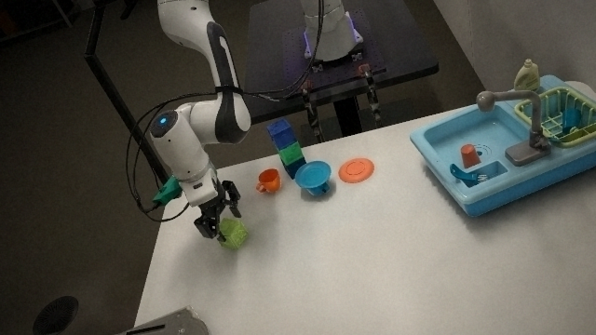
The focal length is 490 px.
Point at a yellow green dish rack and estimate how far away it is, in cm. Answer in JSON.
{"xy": [590, 134], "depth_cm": 101.9}
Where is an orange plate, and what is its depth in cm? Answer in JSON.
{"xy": [359, 174], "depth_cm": 128.4}
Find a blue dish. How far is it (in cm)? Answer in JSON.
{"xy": [316, 169], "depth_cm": 129.1}
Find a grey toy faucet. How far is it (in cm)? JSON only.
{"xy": [540, 147], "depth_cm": 101.9}
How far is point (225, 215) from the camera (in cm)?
133.5
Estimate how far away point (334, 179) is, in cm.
131.3
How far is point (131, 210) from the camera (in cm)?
259.6
